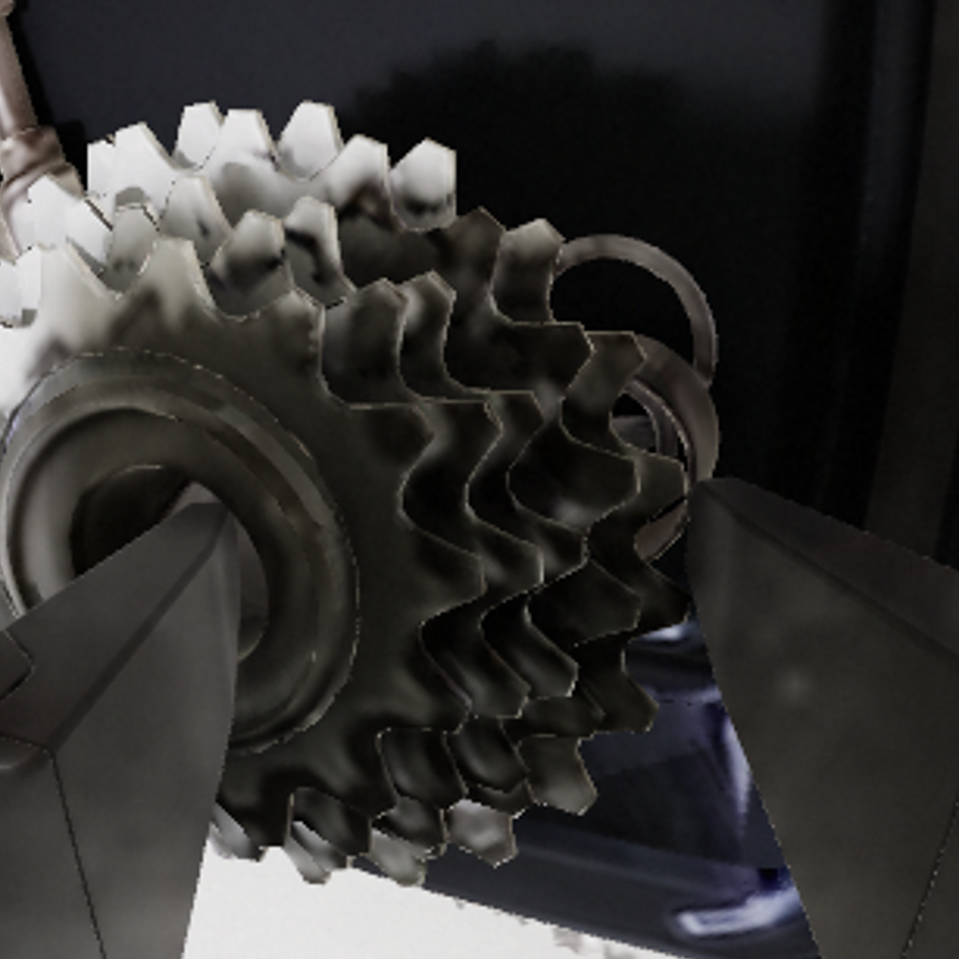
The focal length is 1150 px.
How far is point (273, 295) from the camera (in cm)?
10.2
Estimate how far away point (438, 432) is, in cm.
9.9
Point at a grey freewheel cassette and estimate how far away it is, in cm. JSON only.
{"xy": [260, 273], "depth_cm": 10.2}
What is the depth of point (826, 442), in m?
0.160
